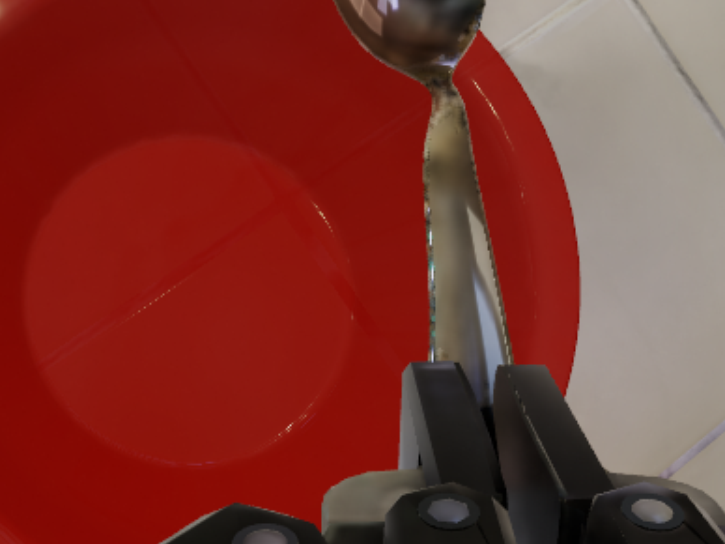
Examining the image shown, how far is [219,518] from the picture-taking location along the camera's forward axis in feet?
0.399

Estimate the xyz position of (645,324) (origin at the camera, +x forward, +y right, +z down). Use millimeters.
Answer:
(335, 72, 13)

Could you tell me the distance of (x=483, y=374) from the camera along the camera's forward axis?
17.5 centimetres

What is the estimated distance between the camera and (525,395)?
0.158 m

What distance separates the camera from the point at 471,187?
0.197m

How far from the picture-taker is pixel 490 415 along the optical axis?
0.171 meters

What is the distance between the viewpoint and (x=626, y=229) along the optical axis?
0.337 m

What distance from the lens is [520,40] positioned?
1.105 feet

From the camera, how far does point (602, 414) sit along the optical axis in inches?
12.88

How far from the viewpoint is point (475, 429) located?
14.9cm
